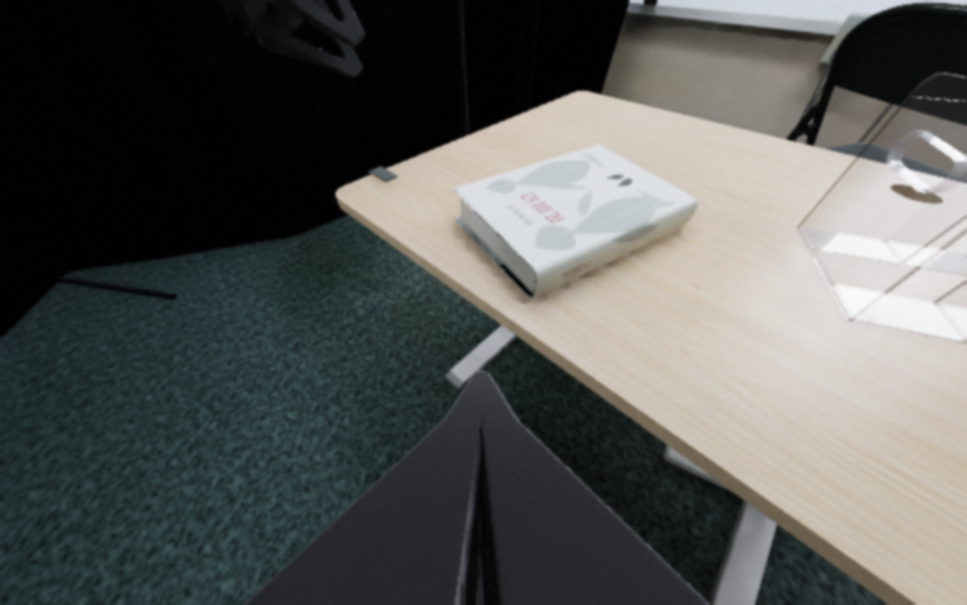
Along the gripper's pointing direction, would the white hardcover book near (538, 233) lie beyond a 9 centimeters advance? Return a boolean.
True
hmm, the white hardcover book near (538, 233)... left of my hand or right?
right
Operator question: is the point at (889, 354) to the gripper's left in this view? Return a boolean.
False
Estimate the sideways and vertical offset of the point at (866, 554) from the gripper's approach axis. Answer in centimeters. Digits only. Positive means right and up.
[20.1, -12.4]
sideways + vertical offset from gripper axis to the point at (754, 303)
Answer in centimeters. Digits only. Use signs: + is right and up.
[24.2, -5.8]
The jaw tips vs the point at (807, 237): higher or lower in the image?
Lower
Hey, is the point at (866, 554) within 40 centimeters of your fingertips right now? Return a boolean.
True
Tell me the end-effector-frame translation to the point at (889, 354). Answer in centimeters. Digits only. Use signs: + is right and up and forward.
[31.7, -7.8, 12.8]
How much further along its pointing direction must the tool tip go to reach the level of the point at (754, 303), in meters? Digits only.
0.178
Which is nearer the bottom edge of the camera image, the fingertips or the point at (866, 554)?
The point at (866, 554)
